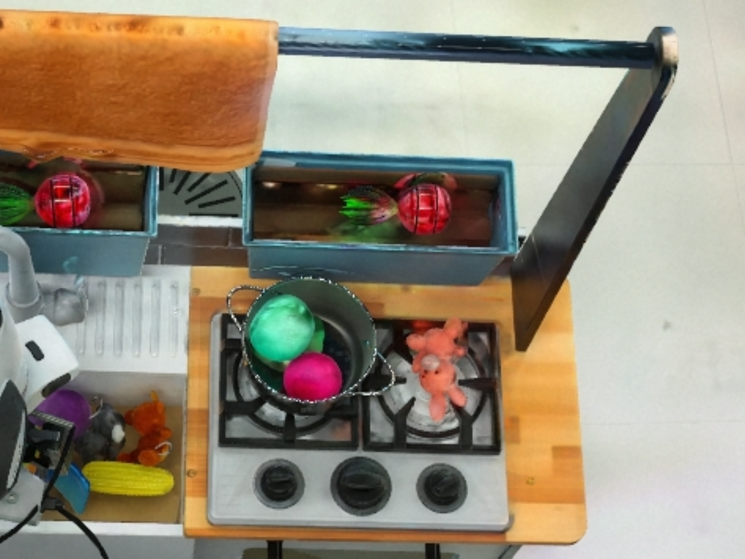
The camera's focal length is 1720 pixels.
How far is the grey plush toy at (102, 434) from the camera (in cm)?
172.0
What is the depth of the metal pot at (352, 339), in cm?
165.8
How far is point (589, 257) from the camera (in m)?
2.46
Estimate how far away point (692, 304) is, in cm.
244.5
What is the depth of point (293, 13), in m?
2.57
